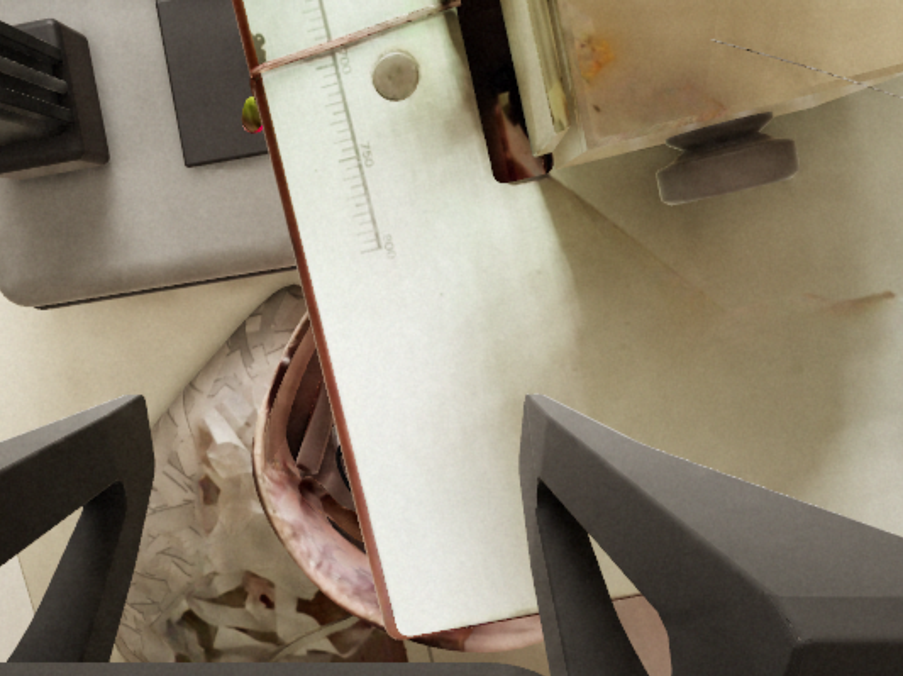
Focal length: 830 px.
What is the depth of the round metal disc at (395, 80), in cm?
42.4
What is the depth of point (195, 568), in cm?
115.4
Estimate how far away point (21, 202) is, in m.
1.037
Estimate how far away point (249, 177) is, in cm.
100.9
